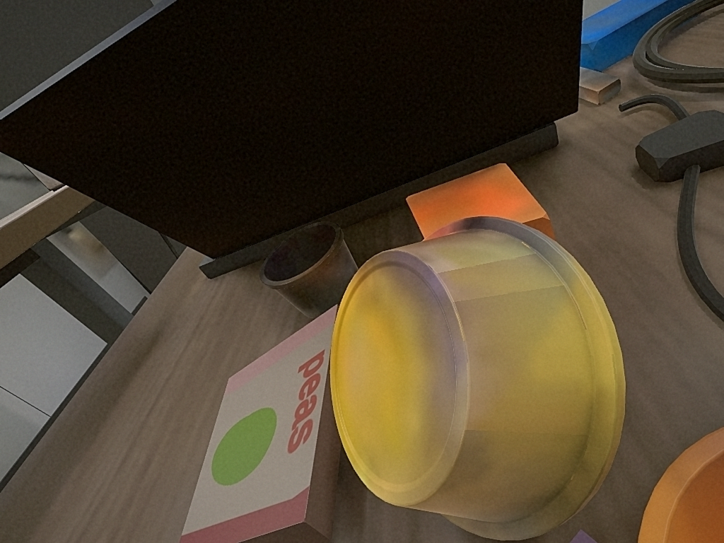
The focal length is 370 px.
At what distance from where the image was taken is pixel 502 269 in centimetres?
9.1

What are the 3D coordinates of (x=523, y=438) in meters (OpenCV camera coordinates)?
(0.034, 0.036, 0.079)

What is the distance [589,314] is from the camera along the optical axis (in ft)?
0.28

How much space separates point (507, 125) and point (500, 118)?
1.2 centimetres

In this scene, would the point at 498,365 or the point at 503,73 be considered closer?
the point at 498,365

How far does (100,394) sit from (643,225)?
1.295ft

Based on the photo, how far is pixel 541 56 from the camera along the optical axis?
0.714 ft

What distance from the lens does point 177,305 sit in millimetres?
371

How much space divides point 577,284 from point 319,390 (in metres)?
0.12

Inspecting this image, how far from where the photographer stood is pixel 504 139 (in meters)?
0.28

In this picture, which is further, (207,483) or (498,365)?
(207,483)

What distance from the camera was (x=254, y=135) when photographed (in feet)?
0.76

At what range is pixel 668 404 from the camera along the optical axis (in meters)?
0.12

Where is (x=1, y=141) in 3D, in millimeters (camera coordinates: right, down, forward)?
(-194, -70, 199)

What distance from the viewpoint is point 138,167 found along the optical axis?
236 millimetres

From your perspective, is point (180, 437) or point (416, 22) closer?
point (416, 22)

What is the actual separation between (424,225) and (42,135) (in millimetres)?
211

